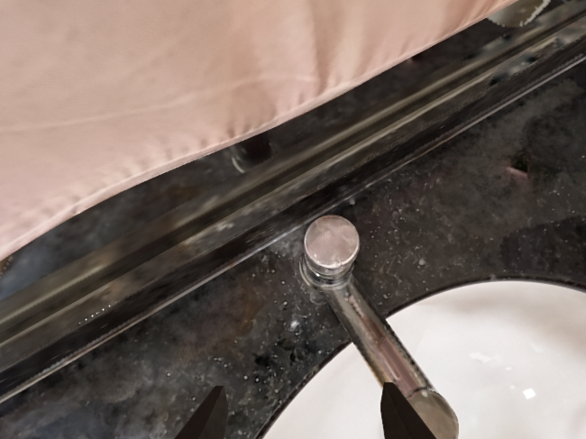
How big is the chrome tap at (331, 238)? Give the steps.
Physical size ~ 3.4 cm
Edge pixels: (331, 214), (331, 274)
Size in pixels = 274 - 214 = 60 px
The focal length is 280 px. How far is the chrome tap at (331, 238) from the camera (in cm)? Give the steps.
Distance from the camera = focal length * physical size / size in pixels = 280 * 3.4 / 60 = 15.9 cm
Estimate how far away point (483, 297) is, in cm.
29.4
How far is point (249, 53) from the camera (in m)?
0.09
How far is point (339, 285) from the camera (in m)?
0.19
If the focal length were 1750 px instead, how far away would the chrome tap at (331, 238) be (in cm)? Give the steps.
Distance from the camera = focal length * physical size / size in pixels = 1750 * 3.4 / 60 = 99.2 cm
